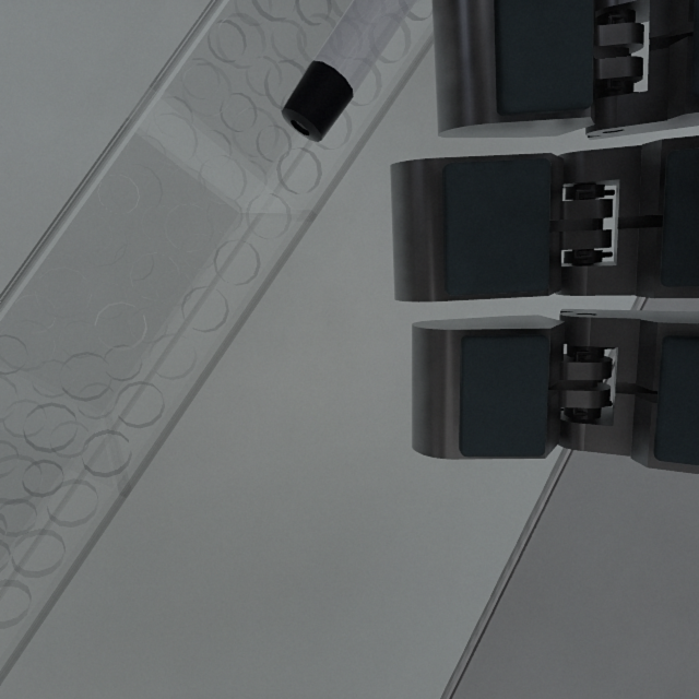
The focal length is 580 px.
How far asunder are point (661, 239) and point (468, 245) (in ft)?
0.108

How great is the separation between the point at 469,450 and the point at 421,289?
0.099 ft

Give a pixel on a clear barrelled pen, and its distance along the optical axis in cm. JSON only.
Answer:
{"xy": [346, 70], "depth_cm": 9.6}

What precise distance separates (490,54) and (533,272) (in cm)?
3.7

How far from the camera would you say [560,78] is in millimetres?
95

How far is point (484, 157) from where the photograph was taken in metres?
0.097

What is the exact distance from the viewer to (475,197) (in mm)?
96

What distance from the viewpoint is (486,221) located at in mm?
97

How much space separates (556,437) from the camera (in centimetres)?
11.2

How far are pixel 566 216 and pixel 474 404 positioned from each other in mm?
39

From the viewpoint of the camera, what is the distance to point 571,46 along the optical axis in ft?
0.308

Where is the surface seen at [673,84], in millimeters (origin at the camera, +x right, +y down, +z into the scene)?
(56, -46, 99)

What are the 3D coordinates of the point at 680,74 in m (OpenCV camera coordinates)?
(0.056, -0.046, 0.097)

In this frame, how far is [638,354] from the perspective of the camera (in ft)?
0.344

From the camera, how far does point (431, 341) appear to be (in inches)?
4.11
